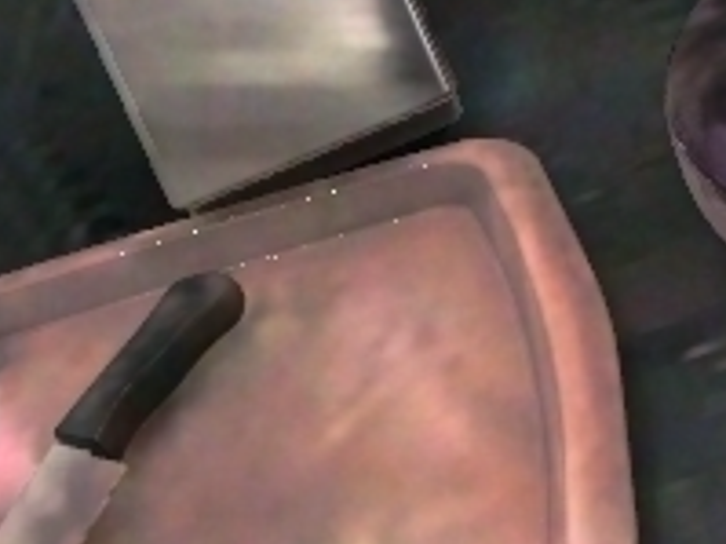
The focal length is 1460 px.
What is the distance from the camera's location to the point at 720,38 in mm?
310

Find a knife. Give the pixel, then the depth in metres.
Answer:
[176, 323], 0.349 metres

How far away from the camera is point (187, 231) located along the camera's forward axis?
37.6 cm

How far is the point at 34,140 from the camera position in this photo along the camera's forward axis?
457 millimetres

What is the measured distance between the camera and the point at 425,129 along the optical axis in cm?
38.6

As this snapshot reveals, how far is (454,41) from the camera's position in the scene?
42.2 centimetres

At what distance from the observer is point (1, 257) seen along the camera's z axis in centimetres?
41.9

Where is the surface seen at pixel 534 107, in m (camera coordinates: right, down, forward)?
(0.045, -0.043, 0.387)

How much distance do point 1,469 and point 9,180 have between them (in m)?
0.12

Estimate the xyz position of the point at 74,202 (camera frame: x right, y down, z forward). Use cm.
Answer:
(-8.0, -1.9, 42.6)

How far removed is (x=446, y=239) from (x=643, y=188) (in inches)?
1.94

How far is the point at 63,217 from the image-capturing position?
1.387ft

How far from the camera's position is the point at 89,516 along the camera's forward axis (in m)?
0.32

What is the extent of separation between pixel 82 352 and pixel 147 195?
0.06 meters
